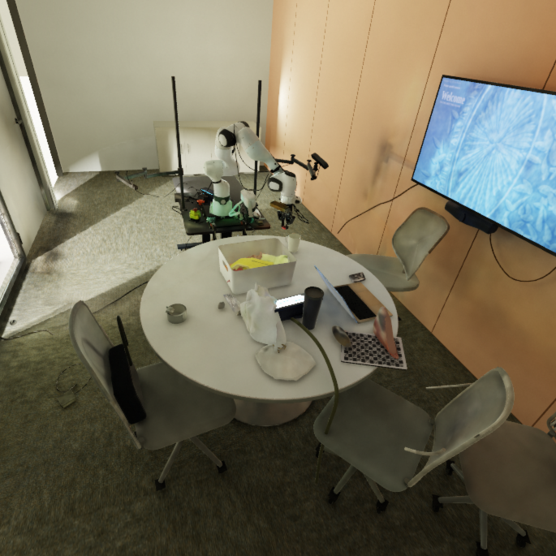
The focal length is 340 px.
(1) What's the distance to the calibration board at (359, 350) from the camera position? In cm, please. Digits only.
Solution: 161
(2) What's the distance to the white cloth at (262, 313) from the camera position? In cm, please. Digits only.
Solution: 161
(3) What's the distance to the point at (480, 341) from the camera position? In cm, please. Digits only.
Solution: 242
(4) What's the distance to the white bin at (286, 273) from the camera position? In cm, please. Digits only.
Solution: 194
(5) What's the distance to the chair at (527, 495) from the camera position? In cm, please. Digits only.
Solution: 140
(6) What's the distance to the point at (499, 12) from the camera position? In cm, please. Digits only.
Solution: 203
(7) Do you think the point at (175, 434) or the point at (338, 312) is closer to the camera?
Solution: point at (175, 434)
